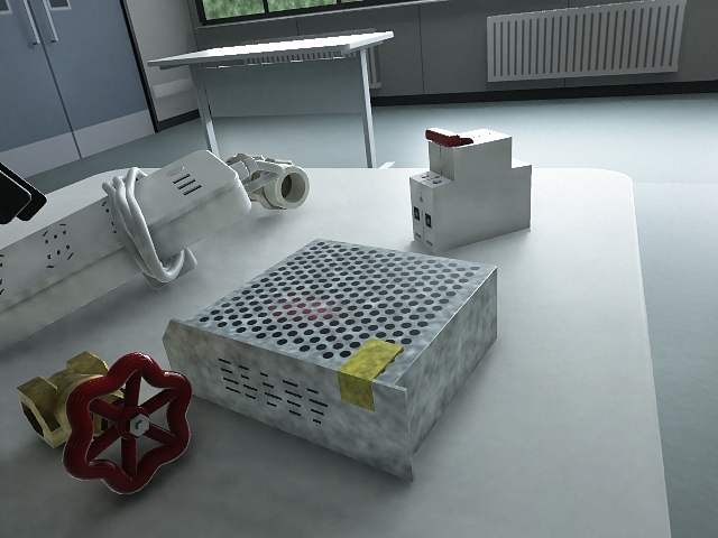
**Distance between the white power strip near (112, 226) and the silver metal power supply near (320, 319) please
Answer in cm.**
About 17.5 cm apart.

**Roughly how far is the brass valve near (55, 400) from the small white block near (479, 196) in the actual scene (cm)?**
Roughly 26.8 cm.

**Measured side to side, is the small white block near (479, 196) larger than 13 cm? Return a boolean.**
false

